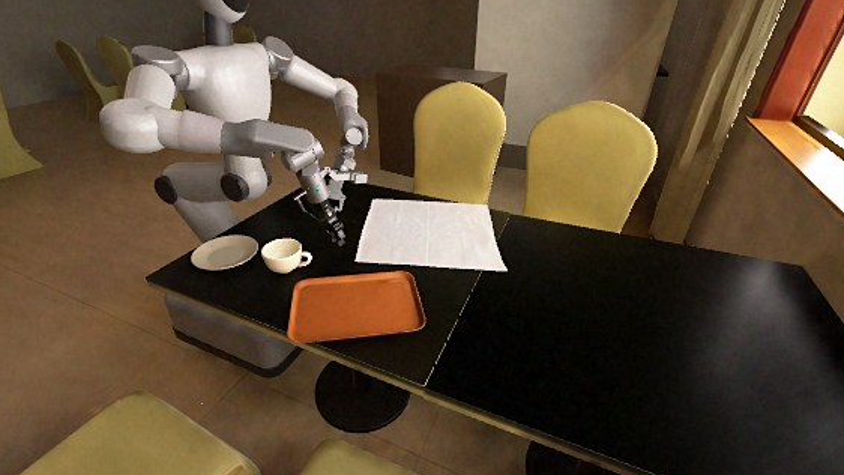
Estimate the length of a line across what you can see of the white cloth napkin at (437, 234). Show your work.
Physical span ≈ 41.8 cm
Opposite edges: (362, 230), (493, 237)
Span in the image = √((493 − 362)² + (237 − 230)²) = 131 px
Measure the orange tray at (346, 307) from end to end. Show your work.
Physical span ≈ 30.8 cm
Opposite edges: (290, 312), (420, 301)
Span in the image = √((420 − 290)² + (312 − 301)²) = 130 px
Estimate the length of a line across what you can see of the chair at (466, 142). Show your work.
Physical span ≈ 43.0 cm
Opposite edges: (414, 132), (499, 149)
Span in the image = √((499 − 414)² + (149 − 132)²) = 87 px
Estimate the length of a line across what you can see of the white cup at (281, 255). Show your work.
Physical span ≈ 10.1 cm
Opposite edges: (264, 262), (301, 248)
Span in the image = √((301 − 264)² + (262 − 248)²) = 40 px
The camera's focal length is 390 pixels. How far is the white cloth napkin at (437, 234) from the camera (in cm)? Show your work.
Distance from the camera = focal length × physical span ÷ span in the image = 390 × 41.8 ÷ 131 = 124.4 cm
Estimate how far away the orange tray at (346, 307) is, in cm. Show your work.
Distance from the camera = focal length × physical span ÷ span in the image = 390 × 30.8 ÷ 130 = 92.4 cm
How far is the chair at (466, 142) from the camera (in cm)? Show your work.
Distance from the camera = focal length × physical span ÷ span in the image = 390 × 43.0 ÷ 87 = 192.8 cm
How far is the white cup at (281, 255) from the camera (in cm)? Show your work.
Distance from the camera = focal length × physical span ÷ span in the image = 390 × 10.1 ÷ 40 = 98.5 cm
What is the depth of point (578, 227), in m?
1.292
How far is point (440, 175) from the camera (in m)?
1.951
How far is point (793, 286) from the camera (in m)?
1.009
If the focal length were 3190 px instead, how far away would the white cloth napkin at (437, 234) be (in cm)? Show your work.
Distance from the camera = focal length × physical span ÷ span in the image = 3190 × 41.8 ÷ 131 = 1017.9 cm
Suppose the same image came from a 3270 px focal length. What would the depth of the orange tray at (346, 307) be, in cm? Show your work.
Distance from the camera = focal length × physical span ÷ span in the image = 3270 × 30.8 ÷ 130 = 774.7 cm
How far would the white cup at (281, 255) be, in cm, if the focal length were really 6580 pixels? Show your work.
Distance from the camera = focal length × physical span ÷ span in the image = 6580 × 10.1 ÷ 40 = 1661.5 cm
